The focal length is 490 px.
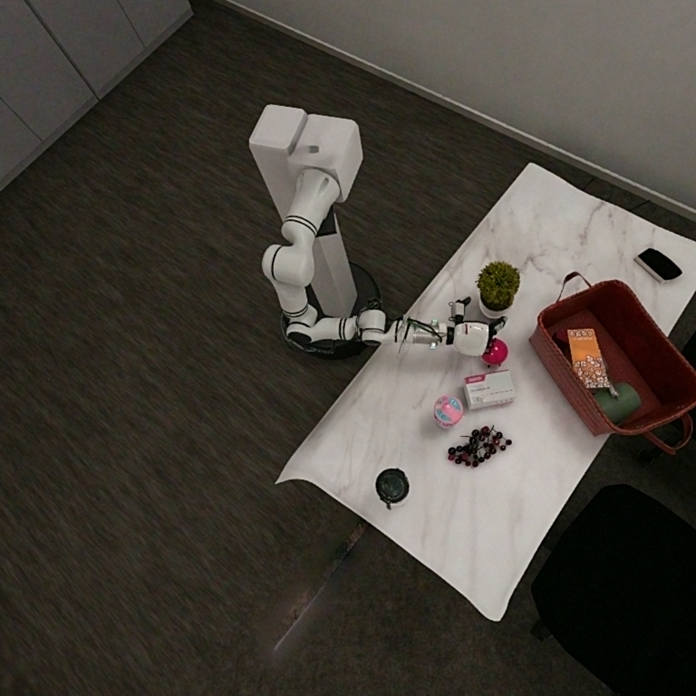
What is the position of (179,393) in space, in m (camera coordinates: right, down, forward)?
(-0.805, 0.219, 2.333)

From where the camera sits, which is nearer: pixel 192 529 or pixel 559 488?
pixel 559 488

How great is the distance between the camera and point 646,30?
5.843 ft

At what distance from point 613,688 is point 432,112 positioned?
2.66 meters

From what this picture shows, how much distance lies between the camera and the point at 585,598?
1409 millimetres

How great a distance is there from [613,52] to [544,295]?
1.19 metres

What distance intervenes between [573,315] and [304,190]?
85.4 cm

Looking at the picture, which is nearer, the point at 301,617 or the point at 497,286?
the point at 497,286

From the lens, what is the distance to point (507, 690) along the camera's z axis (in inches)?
67.99

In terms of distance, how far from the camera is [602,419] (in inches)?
46.94

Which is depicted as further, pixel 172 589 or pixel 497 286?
pixel 172 589

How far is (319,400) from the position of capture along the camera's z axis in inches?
87.36

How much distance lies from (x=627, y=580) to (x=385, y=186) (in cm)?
203.4

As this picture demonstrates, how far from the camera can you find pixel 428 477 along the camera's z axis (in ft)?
4.37

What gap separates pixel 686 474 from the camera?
74.45 inches

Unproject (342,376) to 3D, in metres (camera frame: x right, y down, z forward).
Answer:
(-0.027, 0.132, 2.244)

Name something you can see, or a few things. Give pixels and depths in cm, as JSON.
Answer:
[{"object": "red storage basket", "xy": [615, 314], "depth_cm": 133.8}, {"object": "potted plant", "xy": [497, 304], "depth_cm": 140.1}]

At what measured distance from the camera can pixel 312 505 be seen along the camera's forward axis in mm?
2055
